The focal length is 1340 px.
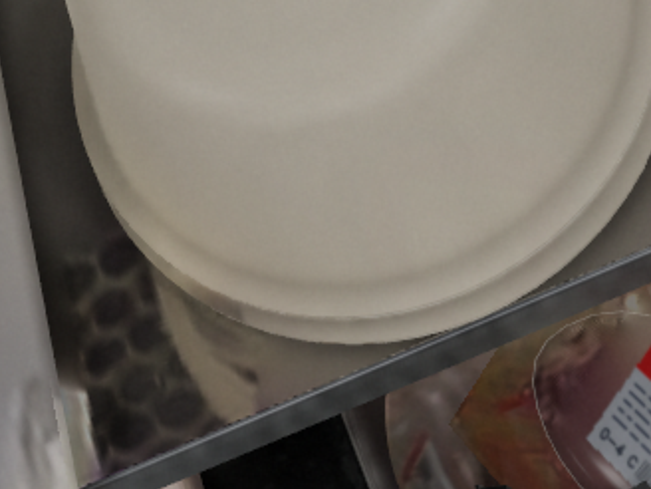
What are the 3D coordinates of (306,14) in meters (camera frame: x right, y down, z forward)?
(-0.005, -0.055, 0.321)

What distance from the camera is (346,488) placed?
3.379 ft

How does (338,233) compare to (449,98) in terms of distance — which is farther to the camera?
(338,233)

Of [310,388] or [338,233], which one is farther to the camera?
[310,388]

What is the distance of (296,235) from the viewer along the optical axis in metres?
0.36

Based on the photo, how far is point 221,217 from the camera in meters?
0.36

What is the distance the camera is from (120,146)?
0.38 m

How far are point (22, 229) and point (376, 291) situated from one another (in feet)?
0.41

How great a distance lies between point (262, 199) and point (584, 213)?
3.84 inches

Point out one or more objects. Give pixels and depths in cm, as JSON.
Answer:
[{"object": "upturned basins", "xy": [457, 36], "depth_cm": 31.7}]

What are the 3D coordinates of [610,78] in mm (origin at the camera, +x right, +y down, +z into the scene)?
(78, -45, 369)

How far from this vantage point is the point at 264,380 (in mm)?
402

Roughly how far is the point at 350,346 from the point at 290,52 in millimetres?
111

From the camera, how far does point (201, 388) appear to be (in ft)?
1.33

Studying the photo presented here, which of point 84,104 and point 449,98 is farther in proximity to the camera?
point 84,104

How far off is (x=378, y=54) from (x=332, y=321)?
103 mm

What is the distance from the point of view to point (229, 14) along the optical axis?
0.33 metres

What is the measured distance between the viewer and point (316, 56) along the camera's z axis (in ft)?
1.04
